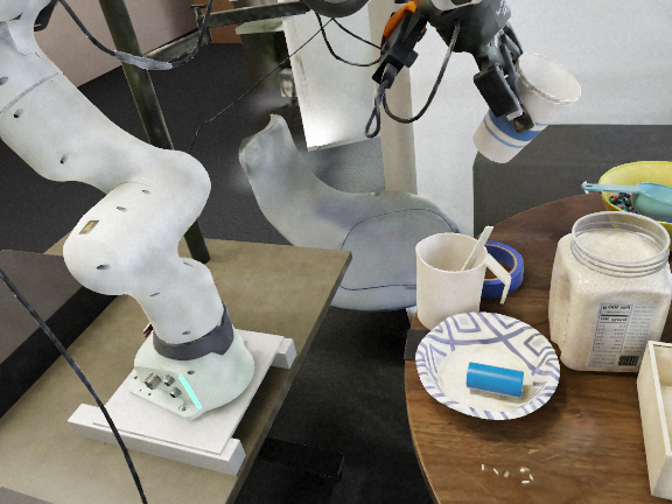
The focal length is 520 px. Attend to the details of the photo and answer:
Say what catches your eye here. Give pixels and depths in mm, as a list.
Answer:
- teal measuring cup [649, 201]: 709 mm
- jar [628, 294]: 501 mm
- cream mug [453, 285]: 596 mm
- paper cup [554, 82]: 645 mm

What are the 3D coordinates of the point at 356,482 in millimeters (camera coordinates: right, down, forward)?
(65, 733, 1655)

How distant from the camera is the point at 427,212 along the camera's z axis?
203.6cm

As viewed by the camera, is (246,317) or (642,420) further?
(246,317)

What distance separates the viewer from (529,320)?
648mm

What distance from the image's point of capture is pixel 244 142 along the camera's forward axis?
193.6 centimetres

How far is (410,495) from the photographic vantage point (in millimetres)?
1597

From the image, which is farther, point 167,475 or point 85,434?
point 85,434

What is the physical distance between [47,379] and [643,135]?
1766 mm

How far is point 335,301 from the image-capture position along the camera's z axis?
1.706 m

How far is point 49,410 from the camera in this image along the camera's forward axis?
38.32 inches

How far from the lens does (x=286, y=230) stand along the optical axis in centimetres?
197.2

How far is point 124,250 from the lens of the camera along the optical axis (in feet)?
2.012

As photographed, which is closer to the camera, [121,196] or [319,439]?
[121,196]

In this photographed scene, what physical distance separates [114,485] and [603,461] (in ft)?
2.336

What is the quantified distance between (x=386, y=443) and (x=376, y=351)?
42.1 cm

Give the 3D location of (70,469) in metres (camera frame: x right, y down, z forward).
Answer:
(-0.440, 0.361, 0.861)

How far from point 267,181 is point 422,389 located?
1.534 meters
